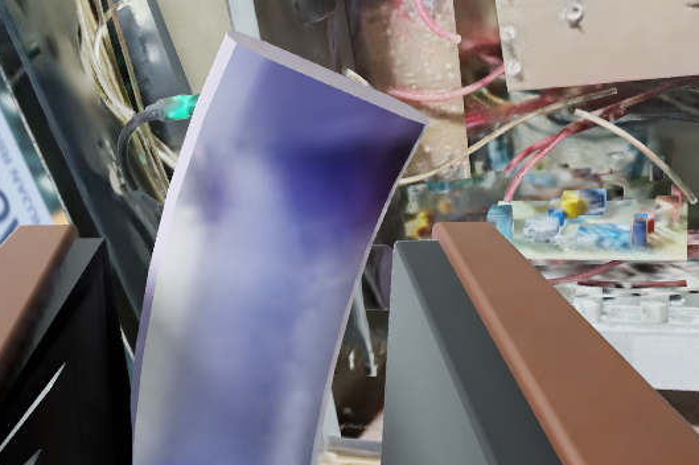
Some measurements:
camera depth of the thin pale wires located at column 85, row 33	15.3 inches
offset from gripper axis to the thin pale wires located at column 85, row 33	Left by 3.0 inches, down by 0.8 inches
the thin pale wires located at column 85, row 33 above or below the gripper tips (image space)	Above
